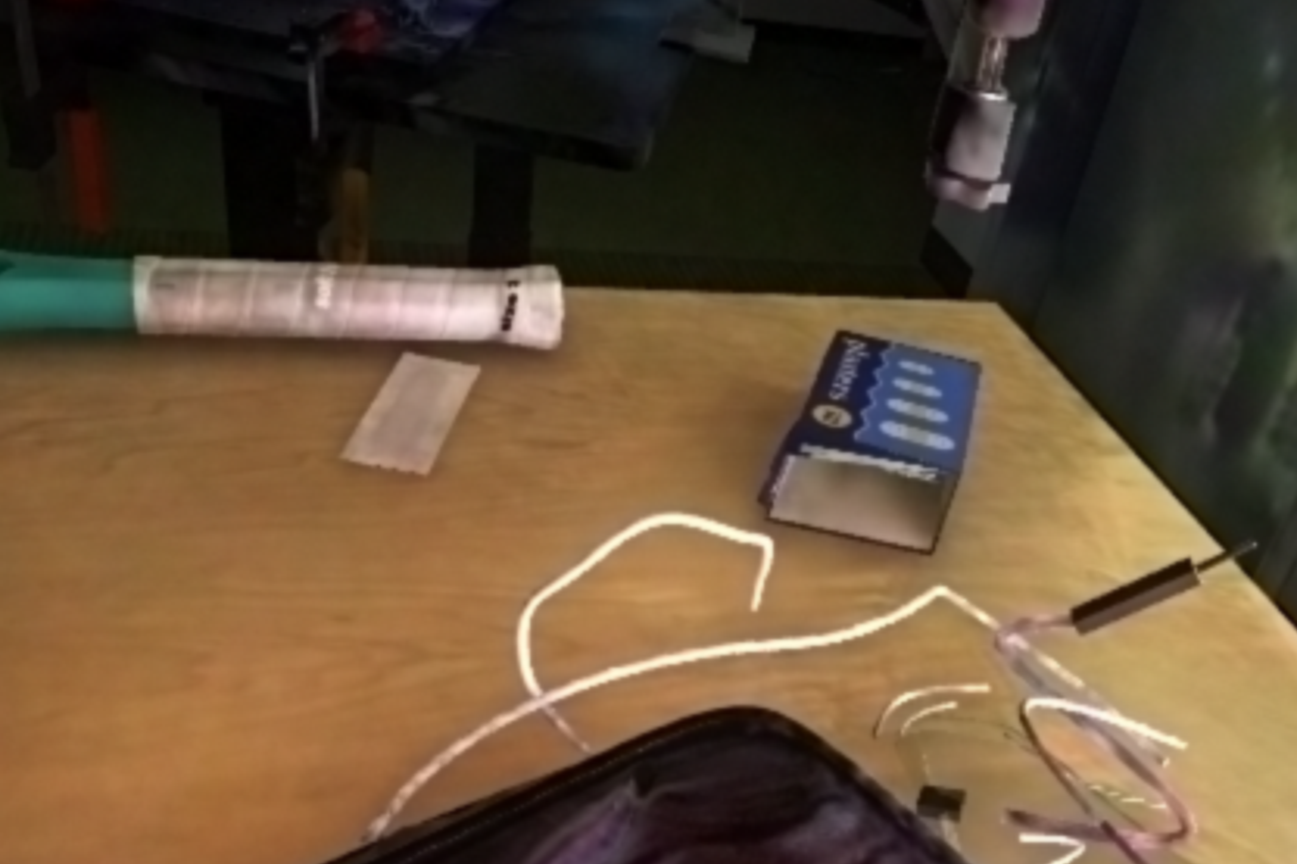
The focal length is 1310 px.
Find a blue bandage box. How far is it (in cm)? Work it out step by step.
Pixel: (902, 478)
Opposite edges: (795, 422), (962, 464)
Size in the image = sqrt((962 - 795)^2 + (464 - 422)^2) = 172 px
Physical size: about 7.1 cm
Distance from the camera = focal length * physical size / size in the image = 1310 * 7.1 / 172 = 54.1 cm
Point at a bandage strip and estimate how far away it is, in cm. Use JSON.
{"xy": [425, 410], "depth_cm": 57.2}
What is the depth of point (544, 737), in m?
0.430
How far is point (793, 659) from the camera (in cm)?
48.6
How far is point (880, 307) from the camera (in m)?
0.753
